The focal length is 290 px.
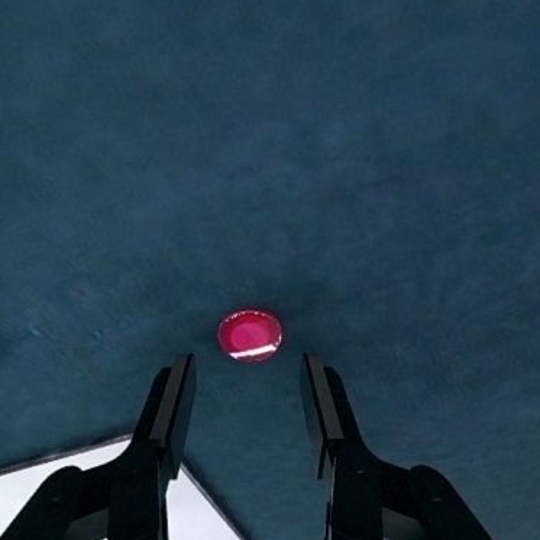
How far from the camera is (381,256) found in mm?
130

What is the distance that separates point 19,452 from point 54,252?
15.1cm

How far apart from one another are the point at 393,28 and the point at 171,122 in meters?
0.08

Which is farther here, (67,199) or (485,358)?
(485,358)

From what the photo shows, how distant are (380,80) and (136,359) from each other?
6.50 inches

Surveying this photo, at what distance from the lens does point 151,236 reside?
11.8 centimetres

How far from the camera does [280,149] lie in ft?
0.34

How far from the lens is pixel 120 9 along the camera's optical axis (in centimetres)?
7.8

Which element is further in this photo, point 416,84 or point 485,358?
point 485,358

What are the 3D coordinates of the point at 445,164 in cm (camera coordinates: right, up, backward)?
(6.7, 4.2, -11.1)

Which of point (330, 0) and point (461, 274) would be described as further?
point (461, 274)

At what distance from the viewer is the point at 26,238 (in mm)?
115

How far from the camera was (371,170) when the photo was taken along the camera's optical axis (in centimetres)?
11.0

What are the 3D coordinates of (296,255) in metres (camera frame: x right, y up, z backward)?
(0.011, 0.008, -0.127)

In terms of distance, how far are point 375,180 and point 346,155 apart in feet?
0.05

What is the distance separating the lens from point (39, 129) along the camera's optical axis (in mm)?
94

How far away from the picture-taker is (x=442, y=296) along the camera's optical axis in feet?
0.47
